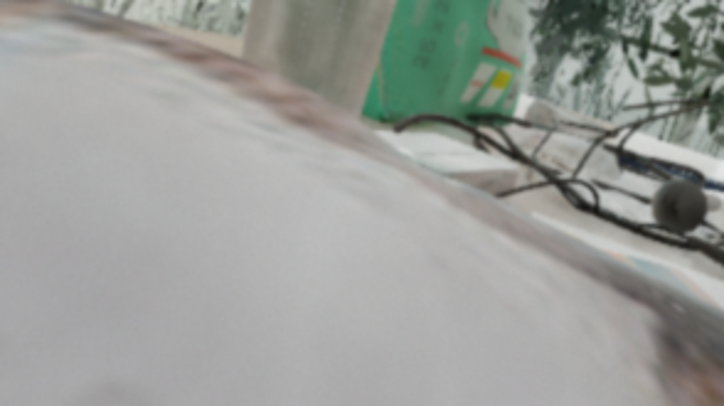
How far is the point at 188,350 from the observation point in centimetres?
8.4

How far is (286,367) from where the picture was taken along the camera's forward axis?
0.087 metres

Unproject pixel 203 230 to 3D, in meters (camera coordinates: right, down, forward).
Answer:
(-0.024, 0.004, 0.104)

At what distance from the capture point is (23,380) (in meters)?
0.073

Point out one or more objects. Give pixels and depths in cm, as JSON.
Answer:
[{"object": "whitish shaker bottle", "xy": [296, 8], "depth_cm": 33.6}]

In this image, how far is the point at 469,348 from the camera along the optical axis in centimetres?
11.1

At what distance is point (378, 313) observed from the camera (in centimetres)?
10.6

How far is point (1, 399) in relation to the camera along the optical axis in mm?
71

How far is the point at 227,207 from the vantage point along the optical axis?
0.111 meters

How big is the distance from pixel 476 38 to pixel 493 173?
245 millimetres

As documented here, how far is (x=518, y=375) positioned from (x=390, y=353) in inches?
1.03

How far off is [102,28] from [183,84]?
3.3 cm

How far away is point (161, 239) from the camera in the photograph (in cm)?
9.9

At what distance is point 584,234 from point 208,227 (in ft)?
0.834

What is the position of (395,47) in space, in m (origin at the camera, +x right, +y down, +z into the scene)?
(0.028, -0.117, 0.479)
